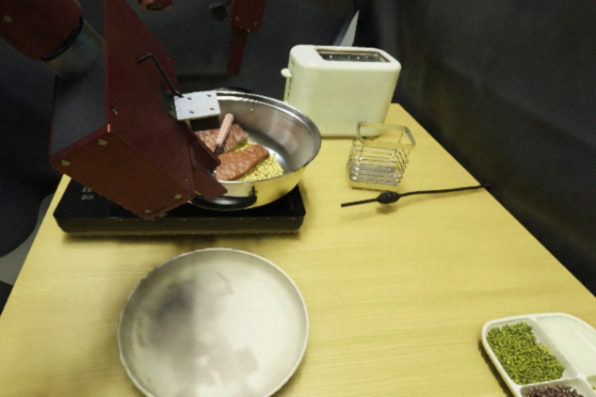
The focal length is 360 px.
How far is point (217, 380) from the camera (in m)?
0.38
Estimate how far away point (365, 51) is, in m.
0.80
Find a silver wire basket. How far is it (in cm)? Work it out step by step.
Pixel: (386, 174)
Opposite edges: (372, 188), (388, 124)
Size in pixels = √((388 - 372)² + (188 - 124)²) = 66 px
Real size ≈ 12.3 cm
Distance = focal length · real size / size in pixels = 360 · 12.3 / 66 = 67.1 cm
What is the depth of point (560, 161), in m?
0.56
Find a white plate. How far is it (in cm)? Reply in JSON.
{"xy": [229, 306], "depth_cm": 44.6}
